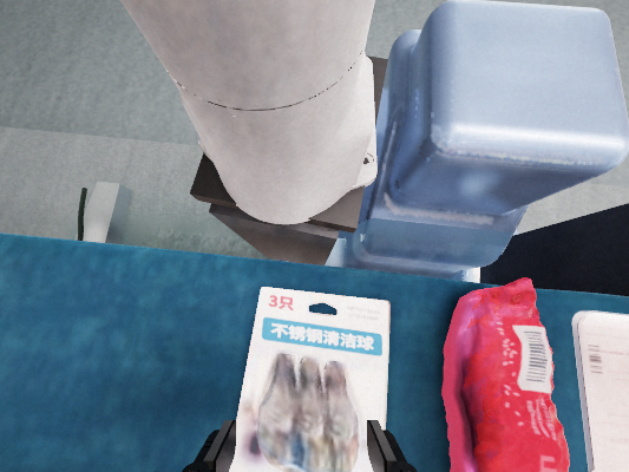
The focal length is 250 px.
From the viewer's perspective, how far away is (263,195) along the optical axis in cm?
20.4

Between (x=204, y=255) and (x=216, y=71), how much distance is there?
193mm

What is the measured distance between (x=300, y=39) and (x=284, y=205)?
139 millimetres

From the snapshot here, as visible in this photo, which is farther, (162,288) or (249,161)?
(162,288)

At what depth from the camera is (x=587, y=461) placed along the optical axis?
0.721 feet

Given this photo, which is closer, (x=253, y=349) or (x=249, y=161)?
(x=249, y=161)

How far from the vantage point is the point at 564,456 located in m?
0.167

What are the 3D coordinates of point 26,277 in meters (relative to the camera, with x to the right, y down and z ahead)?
(-0.293, 0.043, 0.243)

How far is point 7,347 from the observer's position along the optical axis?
0.750 feet

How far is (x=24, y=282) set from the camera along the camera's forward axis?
0.242m

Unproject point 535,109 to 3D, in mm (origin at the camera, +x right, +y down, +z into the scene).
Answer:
(221, -128, 261)

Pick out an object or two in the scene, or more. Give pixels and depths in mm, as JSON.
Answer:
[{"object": "light grey block", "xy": [102, 229], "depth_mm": 930}, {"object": "red snack package", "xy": [517, 386], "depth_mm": 182}]

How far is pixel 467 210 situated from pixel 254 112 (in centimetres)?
39.8

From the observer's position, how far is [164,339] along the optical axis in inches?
9.18

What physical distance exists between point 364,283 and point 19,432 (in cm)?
33.9

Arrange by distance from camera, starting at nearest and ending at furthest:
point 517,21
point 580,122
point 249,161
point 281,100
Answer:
point 281,100
point 249,161
point 580,122
point 517,21

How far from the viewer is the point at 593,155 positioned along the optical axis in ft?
0.852

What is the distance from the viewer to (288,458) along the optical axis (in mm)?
196
